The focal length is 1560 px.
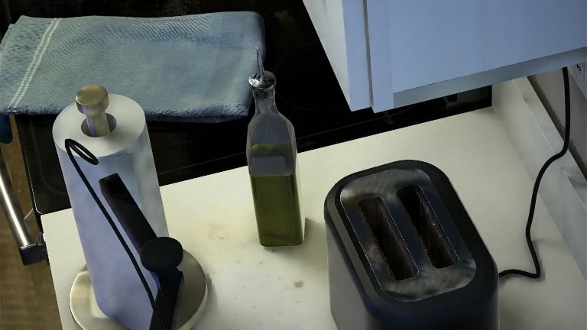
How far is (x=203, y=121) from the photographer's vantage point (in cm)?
215.4

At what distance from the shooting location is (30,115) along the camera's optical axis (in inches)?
86.76

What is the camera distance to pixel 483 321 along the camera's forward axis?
1.677 meters

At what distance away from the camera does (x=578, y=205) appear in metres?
1.850

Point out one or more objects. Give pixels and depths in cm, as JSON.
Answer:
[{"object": "olive oil bottle", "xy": [267, 163], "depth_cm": 187.2}, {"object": "white panel", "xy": [344, 20], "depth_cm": 136.8}]

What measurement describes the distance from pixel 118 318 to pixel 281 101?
0.447 meters

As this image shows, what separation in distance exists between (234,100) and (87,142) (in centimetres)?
46.4

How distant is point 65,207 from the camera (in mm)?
2065

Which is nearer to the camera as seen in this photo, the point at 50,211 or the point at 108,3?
the point at 50,211

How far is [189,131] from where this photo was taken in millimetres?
2149

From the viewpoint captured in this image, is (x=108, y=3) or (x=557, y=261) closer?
(x=557, y=261)

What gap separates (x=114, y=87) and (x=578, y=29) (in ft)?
3.030

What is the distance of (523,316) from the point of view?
1863 millimetres

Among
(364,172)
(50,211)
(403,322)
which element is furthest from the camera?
(50,211)

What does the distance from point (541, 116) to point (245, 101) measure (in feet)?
1.398

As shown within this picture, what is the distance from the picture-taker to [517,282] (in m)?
1.902

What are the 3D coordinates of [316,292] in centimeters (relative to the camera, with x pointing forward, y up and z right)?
(191.9, -15.6, 2.8)

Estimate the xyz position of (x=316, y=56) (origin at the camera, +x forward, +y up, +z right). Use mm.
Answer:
(2236, 155, 33)
